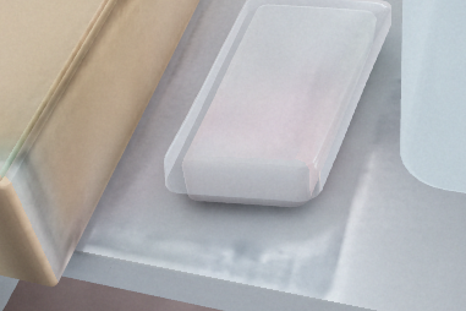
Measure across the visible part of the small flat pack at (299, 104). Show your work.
Physical span ≈ 5.3 cm
Endpoints: (211, 68), (348, 125)
Span in the image = √((348 - 211)² + (125 - 68)²) = 148 px
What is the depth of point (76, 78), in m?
0.224
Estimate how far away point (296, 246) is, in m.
0.234
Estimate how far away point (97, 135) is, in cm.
24.6
